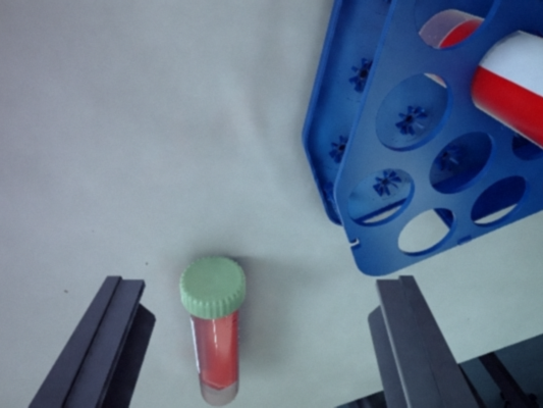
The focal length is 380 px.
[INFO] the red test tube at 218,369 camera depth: 231 millimeters
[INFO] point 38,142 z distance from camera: 156 millimeters
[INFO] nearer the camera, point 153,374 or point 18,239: Point 18,239
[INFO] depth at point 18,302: 204 millimeters
